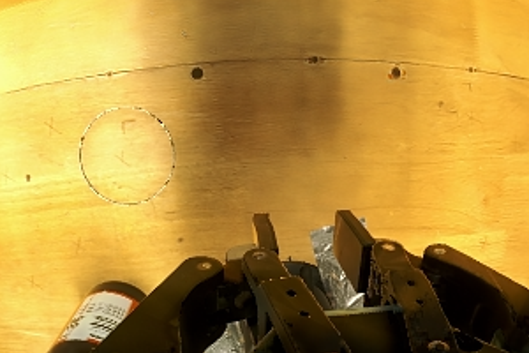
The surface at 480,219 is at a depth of 30.3 centimeters.
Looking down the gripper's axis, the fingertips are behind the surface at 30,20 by 14.5 centimeters.
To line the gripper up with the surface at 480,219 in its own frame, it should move 21.0 centimeters right and 4.9 centimeters down.
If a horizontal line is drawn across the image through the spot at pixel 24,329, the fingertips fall above it.
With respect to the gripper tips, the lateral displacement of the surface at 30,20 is 19.5 centimeters left.
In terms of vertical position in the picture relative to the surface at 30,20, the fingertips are further down.
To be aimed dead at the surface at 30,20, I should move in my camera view up.
